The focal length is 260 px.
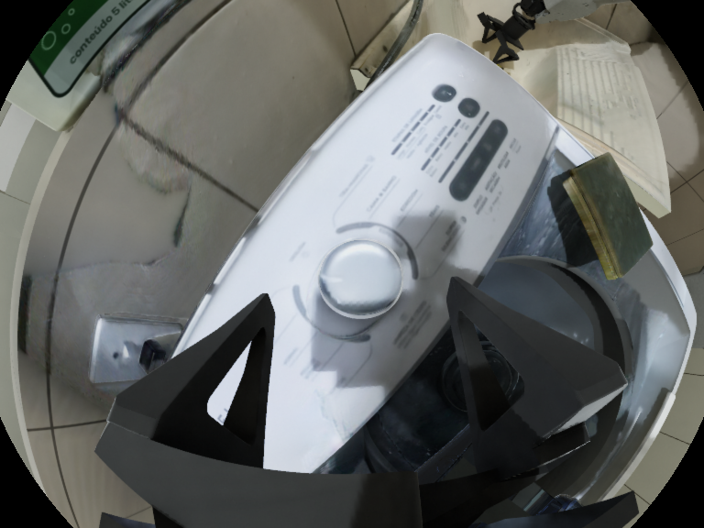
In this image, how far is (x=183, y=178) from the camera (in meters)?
0.207

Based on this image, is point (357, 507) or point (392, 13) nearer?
point (357, 507)

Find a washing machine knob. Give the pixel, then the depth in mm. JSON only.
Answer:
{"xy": [357, 289], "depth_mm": 165}

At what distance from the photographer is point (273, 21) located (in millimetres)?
193

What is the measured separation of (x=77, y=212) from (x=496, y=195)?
13.33 inches

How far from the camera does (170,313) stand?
247 millimetres

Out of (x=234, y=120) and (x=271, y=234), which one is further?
(x=234, y=120)

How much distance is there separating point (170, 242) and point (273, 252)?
4.93 inches

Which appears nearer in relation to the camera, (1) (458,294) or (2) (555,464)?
(2) (555,464)

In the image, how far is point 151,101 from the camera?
141mm

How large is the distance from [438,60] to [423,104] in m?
0.066

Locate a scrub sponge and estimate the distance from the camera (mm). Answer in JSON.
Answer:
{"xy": [623, 219], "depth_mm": 152}

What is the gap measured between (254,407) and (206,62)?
26.6 cm

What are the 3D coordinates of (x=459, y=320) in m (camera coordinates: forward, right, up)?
(0.098, 0.043, -0.022)

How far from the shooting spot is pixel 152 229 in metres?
0.196

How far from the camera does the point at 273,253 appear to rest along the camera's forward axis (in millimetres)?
194

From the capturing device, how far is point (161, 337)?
0.233 m

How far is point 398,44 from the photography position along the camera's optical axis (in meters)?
0.308

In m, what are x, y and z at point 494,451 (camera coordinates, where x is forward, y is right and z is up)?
(0.062, 0.046, -0.061)
